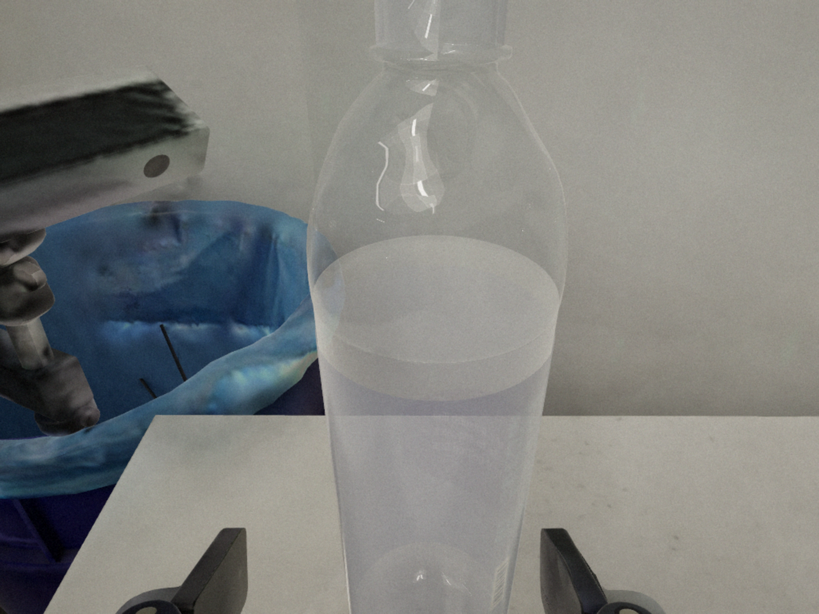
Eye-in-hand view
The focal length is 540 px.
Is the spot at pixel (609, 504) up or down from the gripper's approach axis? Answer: For pointing at the spot at pixel (609, 504), the required vertical shift in the tool frame is down.
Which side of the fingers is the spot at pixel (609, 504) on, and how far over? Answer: Close to 0.128 metres right.
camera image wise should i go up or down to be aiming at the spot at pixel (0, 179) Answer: Head up to aim at the spot at pixel (0, 179).
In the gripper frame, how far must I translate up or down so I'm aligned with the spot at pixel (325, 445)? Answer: The gripper's vertical error to the spot at pixel (325, 445), expressed in its own frame, is 0.037 metres down.
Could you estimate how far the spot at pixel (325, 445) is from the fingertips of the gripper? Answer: About 0.217 metres from the spot at pixel (325, 445).
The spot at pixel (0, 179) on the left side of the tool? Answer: yes
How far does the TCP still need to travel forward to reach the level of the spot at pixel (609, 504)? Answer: Close to 0.164 metres.
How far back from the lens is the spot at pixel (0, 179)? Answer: It's about 0.184 metres away.
